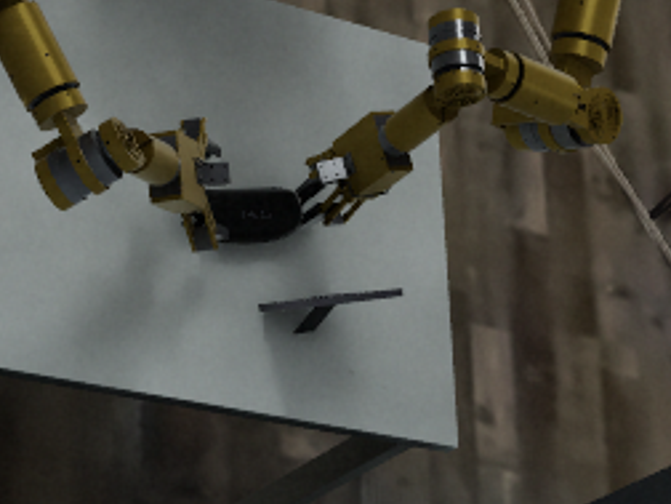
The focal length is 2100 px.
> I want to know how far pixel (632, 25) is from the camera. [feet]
14.6 feet
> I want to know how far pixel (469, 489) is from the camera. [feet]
12.3 feet
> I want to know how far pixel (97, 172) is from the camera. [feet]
7.5 feet
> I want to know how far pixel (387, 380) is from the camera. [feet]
9.1 feet
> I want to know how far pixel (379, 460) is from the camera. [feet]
9.6 feet
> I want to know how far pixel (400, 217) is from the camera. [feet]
9.5 feet
